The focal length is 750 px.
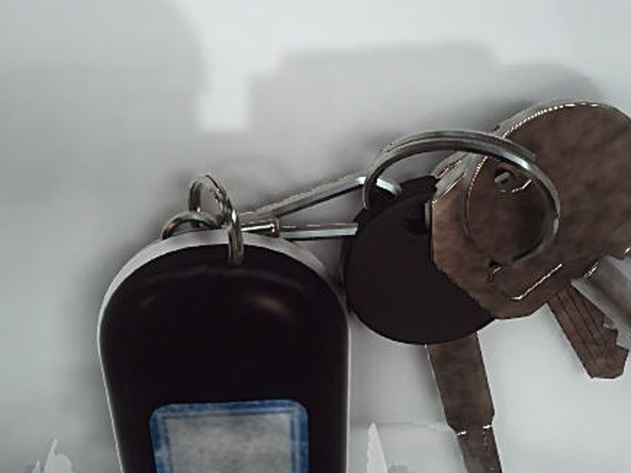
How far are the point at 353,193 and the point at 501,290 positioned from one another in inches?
0.97

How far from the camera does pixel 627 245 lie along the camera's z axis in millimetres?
106

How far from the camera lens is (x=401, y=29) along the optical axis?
3.80 inches

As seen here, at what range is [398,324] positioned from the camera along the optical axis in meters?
0.111

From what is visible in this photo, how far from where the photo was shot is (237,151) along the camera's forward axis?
102 millimetres

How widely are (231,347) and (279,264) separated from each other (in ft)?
0.044

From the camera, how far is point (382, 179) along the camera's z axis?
101 millimetres

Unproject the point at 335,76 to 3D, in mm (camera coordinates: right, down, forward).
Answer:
(2, -21, 98)

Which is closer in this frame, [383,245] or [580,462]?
[383,245]

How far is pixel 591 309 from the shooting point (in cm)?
11.7

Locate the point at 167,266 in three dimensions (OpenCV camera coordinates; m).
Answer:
(-0.019, 0.004, 0.097)

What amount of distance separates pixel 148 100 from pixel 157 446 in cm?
5.0

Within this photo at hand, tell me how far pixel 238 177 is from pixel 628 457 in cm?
8.6

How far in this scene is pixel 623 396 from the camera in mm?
128

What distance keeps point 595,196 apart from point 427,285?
0.96 inches

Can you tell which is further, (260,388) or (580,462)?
(580,462)

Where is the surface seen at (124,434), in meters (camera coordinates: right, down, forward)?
(-0.029, 0.030, 0.109)

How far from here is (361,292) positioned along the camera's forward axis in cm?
10.7

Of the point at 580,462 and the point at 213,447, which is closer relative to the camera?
the point at 213,447

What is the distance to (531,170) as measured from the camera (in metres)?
0.090
